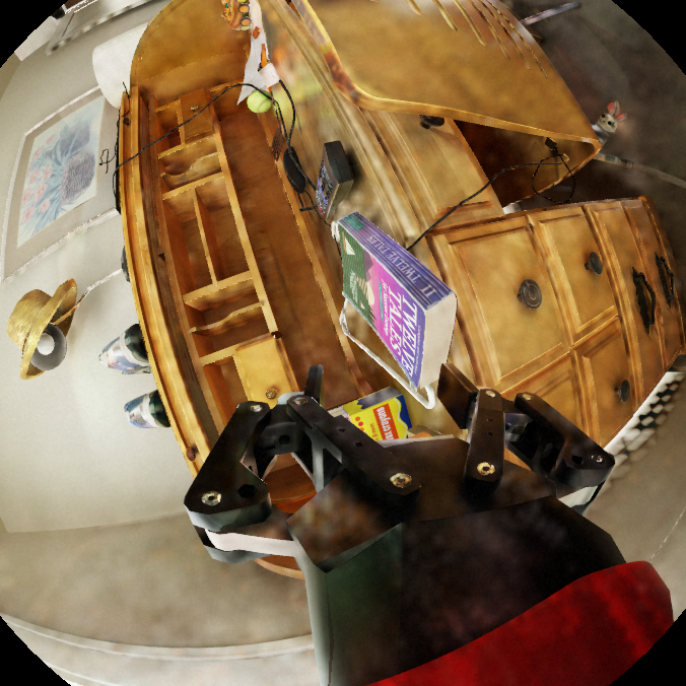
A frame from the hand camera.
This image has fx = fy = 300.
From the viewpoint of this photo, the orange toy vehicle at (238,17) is 37.8 cm away.
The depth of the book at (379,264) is 24.8 cm.
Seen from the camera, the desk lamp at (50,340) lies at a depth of 50.8 cm.
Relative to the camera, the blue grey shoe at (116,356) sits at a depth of 48.2 cm.
